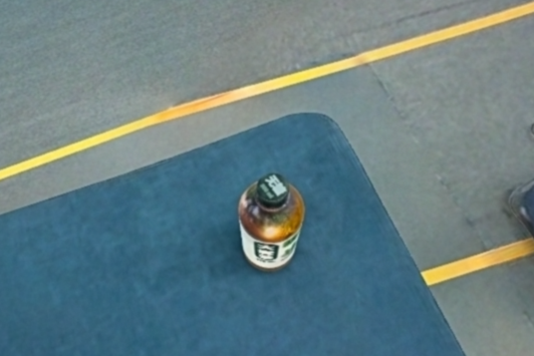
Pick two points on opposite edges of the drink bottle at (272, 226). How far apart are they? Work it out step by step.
Actual size ≈ 6.0 cm
Edges: (240, 225), (300, 228)
Size in pixels = √((300 − 240)² + (228 − 225)²) = 60 px
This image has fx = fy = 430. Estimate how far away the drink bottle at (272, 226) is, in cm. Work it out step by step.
Distance = focal length × actual size ÷ size in pixels = 430 × 6.0 ÷ 60 = 43.0 cm
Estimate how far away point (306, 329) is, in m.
0.51
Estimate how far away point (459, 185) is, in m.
1.36
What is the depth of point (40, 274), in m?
0.56
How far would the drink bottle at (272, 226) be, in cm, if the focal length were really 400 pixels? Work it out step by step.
Distance = focal length × actual size ÷ size in pixels = 400 × 6.0 ÷ 60 = 40.0 cm
